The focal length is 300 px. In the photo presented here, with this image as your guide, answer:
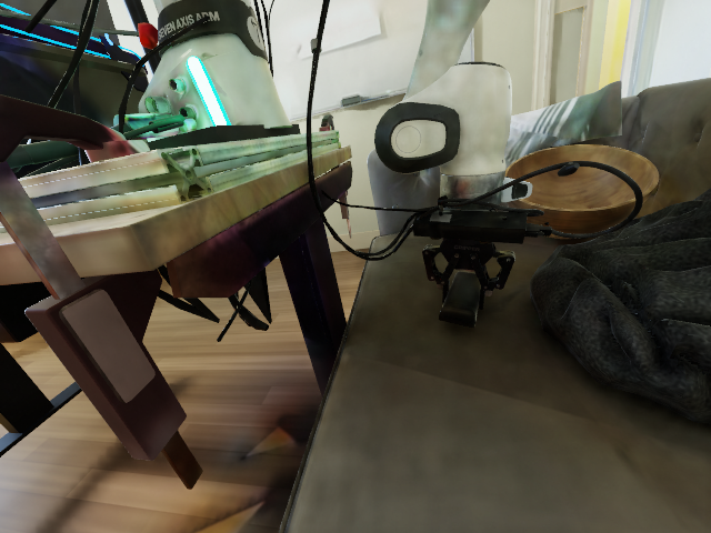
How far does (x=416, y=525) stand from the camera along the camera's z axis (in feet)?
0.874

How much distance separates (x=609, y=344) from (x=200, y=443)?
1.092m

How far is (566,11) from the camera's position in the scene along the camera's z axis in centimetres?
147.8

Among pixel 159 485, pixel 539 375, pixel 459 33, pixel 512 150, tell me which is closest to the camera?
pixel 539 375

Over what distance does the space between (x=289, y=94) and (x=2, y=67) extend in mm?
1711

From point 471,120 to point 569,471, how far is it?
388mm

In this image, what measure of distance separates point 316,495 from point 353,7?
83.38 inches

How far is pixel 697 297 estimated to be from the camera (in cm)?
27.6

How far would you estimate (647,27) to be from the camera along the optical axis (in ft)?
2.824

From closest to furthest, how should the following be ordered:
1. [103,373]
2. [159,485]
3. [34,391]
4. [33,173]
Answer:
[103,373] → [33,173] → [159,485] → [34,391]

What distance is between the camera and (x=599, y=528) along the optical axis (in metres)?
0.243

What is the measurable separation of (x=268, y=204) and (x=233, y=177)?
47mm

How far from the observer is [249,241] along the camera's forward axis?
0.273 m

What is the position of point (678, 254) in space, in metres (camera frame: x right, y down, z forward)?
(0.353, -0.013, 0.323)

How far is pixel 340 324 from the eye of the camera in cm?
55.7

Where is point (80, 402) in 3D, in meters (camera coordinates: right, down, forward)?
(-1.153, 0.571, 1.238)

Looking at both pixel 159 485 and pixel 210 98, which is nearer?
pixel 210 98

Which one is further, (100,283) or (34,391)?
(34,391)

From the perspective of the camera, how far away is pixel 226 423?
987 millimetres

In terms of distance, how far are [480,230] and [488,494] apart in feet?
0.893

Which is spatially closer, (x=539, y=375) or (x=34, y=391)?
(x=539, y=375)

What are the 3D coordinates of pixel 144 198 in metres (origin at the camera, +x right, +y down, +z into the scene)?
(-0.149, -0.048, 0.209)

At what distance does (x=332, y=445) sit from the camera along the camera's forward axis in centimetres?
34.8
